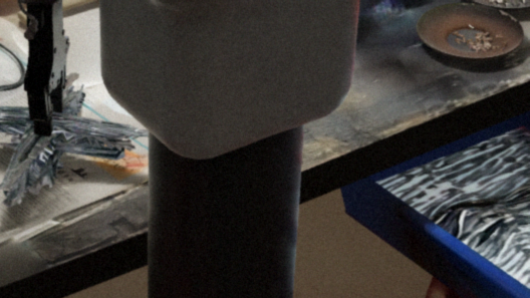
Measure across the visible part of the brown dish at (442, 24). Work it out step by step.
True span ≈ 11.7 cm
Opposite edges: (417, 32), (523, 32)
Span in pixels = 523 - 417 = 106 px
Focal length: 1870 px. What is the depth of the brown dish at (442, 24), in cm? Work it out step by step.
Distance = focal length · true span / span in pixels = 1870 · 11.7 / 106 = 206.4 cm
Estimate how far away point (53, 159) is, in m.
1.880
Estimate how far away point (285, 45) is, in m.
1.435
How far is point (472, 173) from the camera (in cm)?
207.4
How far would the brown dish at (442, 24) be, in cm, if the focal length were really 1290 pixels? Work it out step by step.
Distance = focal length · true span / span in pixels = 1290 · 11.7 / 106 = 142.4 cm
